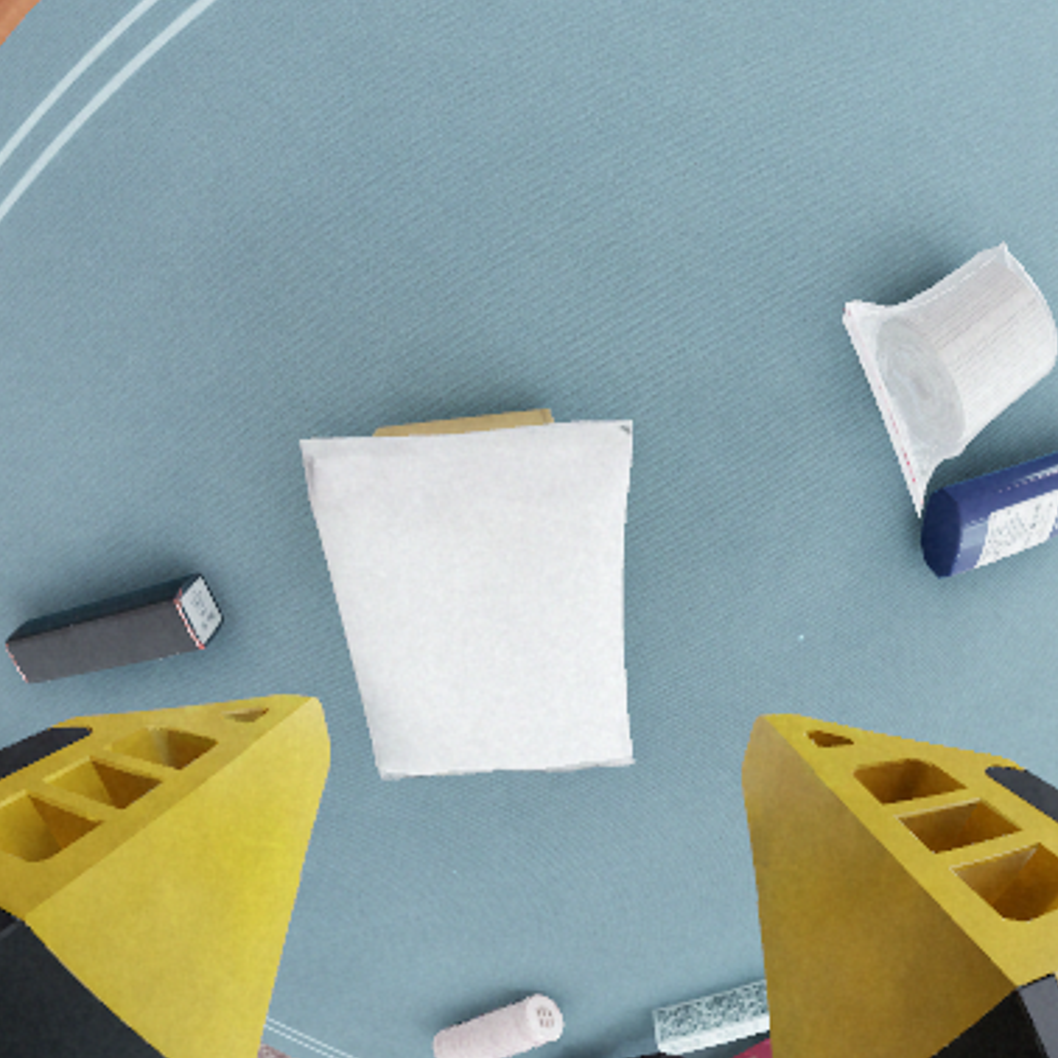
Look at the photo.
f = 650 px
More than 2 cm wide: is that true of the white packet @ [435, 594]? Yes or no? yes
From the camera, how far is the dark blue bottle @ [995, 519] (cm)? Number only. 15.0
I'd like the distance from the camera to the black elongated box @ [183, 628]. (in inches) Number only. 6.2
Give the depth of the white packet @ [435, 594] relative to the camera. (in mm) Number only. 104
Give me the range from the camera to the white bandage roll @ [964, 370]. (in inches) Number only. 4.9
